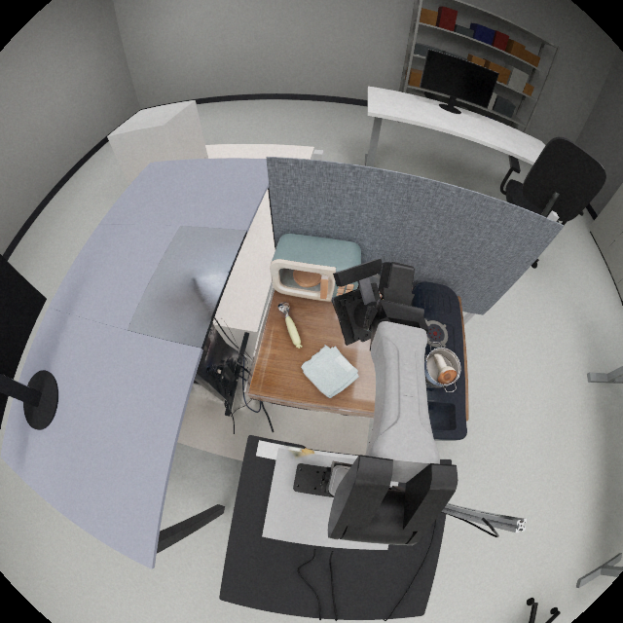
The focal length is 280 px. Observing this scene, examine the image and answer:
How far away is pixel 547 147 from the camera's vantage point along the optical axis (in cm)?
98.3

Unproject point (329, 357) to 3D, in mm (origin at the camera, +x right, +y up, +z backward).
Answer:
(47, -120, -715)

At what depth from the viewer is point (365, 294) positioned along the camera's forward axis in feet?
1.618

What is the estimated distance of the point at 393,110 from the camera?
150.9 centimetres

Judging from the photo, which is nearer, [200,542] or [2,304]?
[2,304]

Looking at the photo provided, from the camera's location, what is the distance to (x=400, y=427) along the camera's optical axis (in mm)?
225

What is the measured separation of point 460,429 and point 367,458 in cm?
53.8

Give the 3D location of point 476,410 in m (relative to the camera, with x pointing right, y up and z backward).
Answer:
(0.909, -0.544, -1.288)

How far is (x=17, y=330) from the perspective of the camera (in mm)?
477

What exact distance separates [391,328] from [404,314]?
43mm

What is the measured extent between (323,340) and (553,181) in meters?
1.735

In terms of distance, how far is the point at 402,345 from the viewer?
0.308 meters

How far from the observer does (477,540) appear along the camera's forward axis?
36.39 inches

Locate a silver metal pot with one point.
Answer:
(430, 368)

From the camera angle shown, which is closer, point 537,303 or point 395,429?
point 395,429

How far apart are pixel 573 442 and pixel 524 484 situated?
1.809 feet

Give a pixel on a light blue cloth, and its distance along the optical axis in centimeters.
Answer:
(321, 371), 69.7 centimeters

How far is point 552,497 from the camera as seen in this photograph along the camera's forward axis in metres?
0.971

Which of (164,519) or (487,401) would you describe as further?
(487,401)
